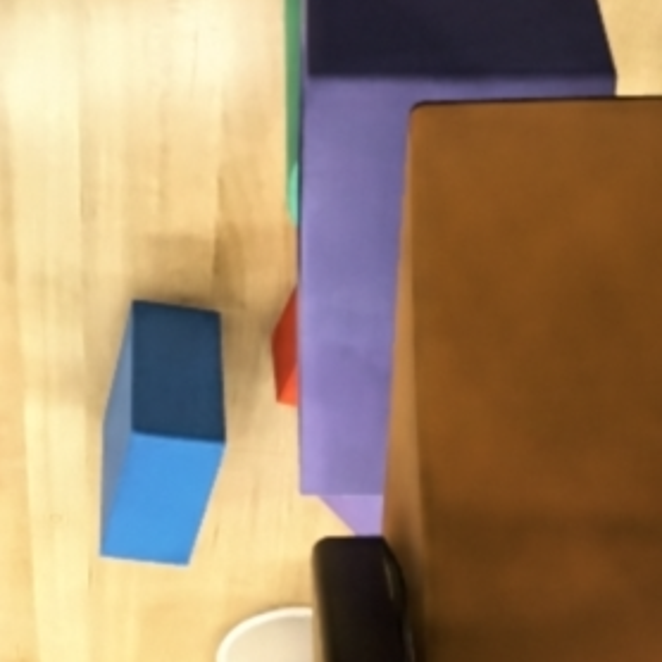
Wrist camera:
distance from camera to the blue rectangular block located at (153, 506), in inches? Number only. 24.7
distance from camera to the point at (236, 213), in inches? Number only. 24.8
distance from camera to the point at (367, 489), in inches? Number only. 9.4
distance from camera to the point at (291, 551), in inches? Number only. 30.4
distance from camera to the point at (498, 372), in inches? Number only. 5.4
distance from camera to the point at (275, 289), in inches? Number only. 25.9
